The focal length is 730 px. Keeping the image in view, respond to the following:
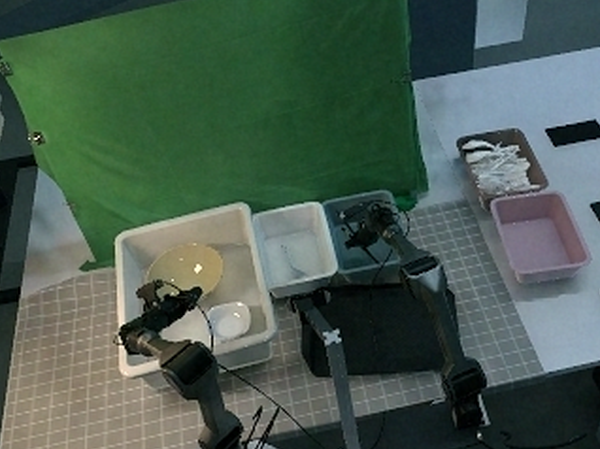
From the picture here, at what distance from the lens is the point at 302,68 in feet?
6.461

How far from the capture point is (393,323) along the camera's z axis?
6.656 feet

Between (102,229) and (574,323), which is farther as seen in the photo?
(102,229)

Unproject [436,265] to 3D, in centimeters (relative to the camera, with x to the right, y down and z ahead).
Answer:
(33.0, 9.8, 174.1)

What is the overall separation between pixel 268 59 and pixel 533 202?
906 millimetres

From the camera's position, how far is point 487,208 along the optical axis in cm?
226.1

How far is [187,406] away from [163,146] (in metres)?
0.707

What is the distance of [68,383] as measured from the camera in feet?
6.737

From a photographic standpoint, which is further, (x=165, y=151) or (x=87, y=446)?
(x=165, y=151)

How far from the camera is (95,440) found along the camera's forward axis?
75.57 inches

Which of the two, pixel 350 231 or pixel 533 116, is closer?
pixel 350 231

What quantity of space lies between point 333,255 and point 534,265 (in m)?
0.596

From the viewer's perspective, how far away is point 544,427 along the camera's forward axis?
2.536m

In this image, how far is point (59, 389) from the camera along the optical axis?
2.045m

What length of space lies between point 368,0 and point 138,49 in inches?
22.95

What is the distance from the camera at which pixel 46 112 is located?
6.358ft

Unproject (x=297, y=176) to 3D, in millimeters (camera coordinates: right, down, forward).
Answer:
(-6, -145, 2232)
